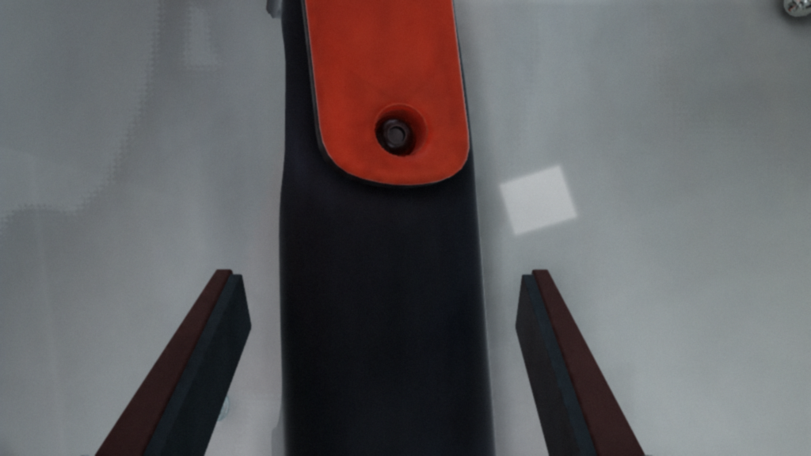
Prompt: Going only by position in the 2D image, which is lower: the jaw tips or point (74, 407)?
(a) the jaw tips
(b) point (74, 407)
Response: (b) point (74, 407)

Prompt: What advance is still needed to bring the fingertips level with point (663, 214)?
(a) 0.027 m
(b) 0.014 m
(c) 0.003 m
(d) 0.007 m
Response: (a) 0.027 m

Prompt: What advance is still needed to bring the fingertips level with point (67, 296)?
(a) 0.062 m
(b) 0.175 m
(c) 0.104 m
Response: (a) 0.062 m

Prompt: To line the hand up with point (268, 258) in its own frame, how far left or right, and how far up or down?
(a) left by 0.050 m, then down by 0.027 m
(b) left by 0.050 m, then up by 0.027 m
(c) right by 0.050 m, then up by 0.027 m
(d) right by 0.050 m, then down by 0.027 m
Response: (a) left by 0.050 m, then down by 0.027 m

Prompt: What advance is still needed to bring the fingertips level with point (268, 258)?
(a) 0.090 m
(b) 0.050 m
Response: (b) 0.050 m

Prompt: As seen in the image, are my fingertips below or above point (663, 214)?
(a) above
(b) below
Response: (b) below

